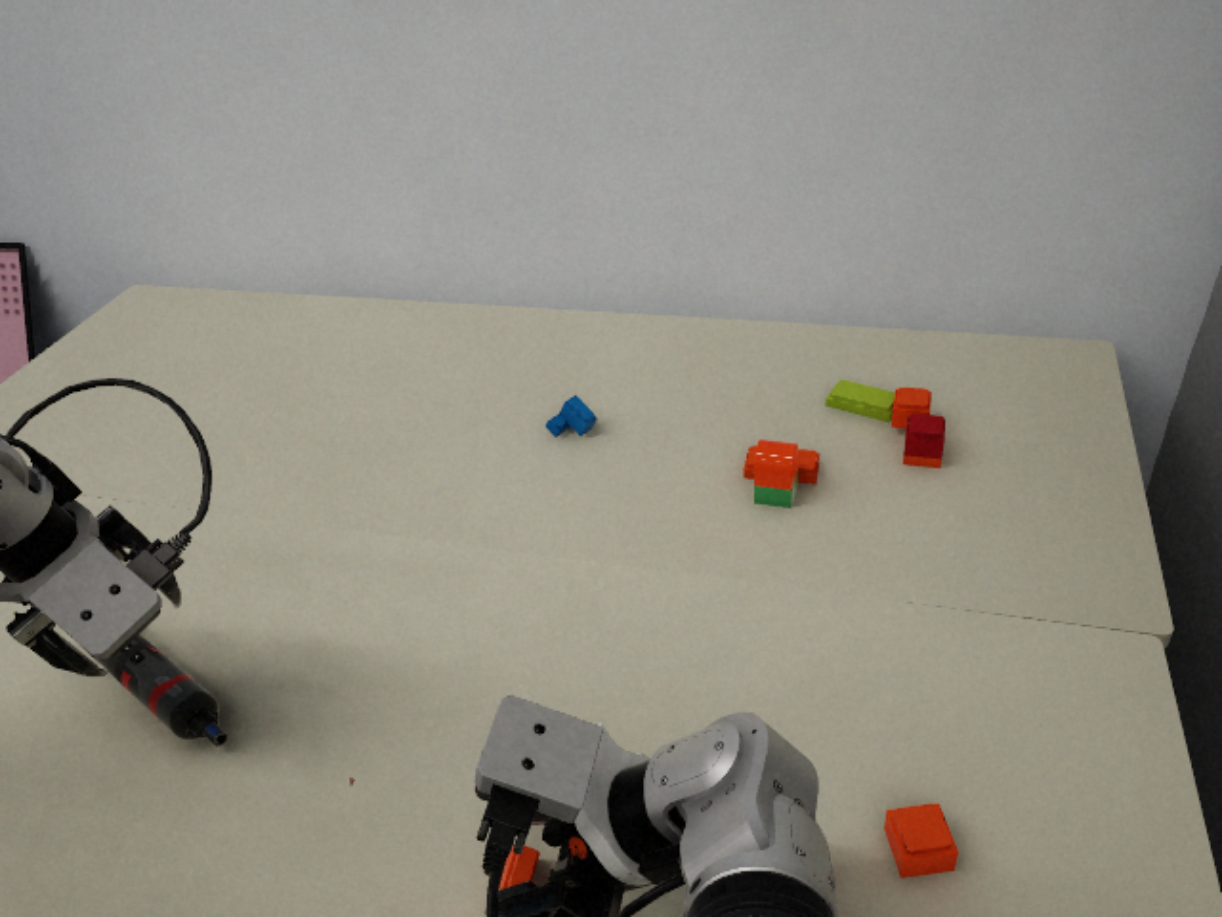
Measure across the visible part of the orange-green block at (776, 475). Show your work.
Actual span ≈ 5.6 cm
Opposite edges: (776, 441), (776, 506)
Span in the image = 506 - 441 = 65 px
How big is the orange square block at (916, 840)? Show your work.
Actual span ≈ 3.7 cm
Opposite edges: (889, 846), (950, 834)
Span in the image = √((950 - 889)² + (846 - 834)²) = 62 px
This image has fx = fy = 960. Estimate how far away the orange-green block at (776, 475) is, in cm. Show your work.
Depth = focal length · actual span / span in the image = 960 · 5.6 / 65 = 82.7 cm
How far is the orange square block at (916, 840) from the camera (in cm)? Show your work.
Depth = focal length · actual span / span in the image = 960 · 3.7 / 62 = 57.3 cm
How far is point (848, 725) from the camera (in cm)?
63.2
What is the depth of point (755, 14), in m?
0.854
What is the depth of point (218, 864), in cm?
60.0
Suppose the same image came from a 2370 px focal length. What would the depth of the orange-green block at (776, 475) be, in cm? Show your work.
Depth = focal length · actual span / span in the image = 2370 · 5.6 / 65 = 204.2 cm
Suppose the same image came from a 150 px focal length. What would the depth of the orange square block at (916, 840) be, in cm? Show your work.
Depth = focal length · actual span / span in the image = 150 · 3.7 / 62 = 9.0 cm
